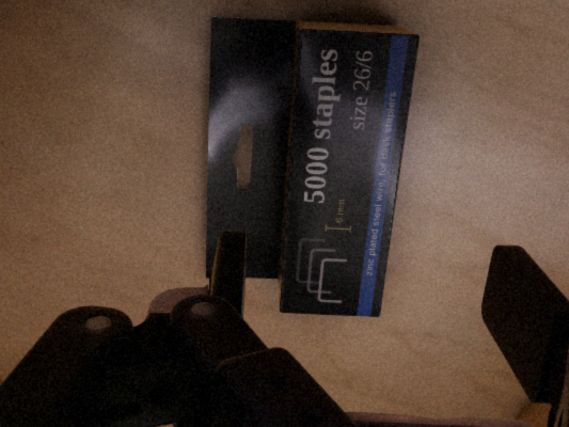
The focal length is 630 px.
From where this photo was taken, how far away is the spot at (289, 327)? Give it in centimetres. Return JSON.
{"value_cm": 28.9}
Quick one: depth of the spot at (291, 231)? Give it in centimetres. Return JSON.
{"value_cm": 23.6}
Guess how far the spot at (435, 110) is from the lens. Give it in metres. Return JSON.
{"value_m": 0.252}
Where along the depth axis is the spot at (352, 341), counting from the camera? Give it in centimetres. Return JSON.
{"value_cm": 29.2}
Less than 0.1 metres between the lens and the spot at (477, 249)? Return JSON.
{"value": false}
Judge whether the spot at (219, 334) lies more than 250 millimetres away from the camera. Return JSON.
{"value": false}
